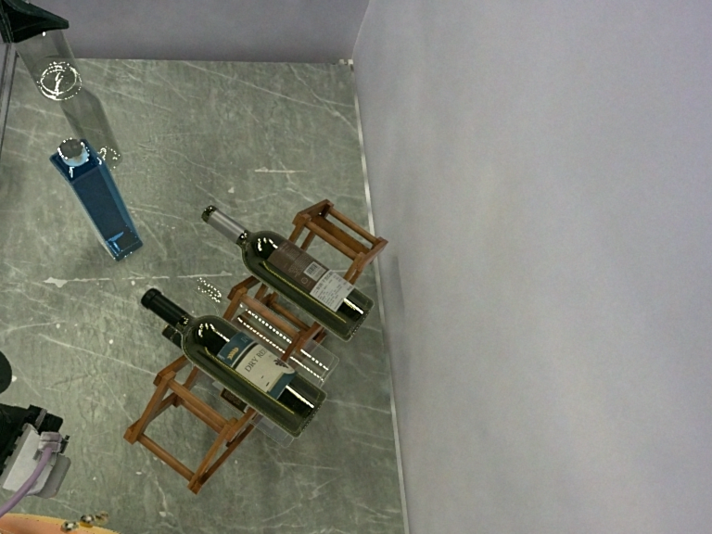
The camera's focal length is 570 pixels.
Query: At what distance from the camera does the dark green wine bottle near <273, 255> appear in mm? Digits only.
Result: 828
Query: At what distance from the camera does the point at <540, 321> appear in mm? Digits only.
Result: 497
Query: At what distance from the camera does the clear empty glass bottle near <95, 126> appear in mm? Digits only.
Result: 995
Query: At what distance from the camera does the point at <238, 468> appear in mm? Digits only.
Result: 952
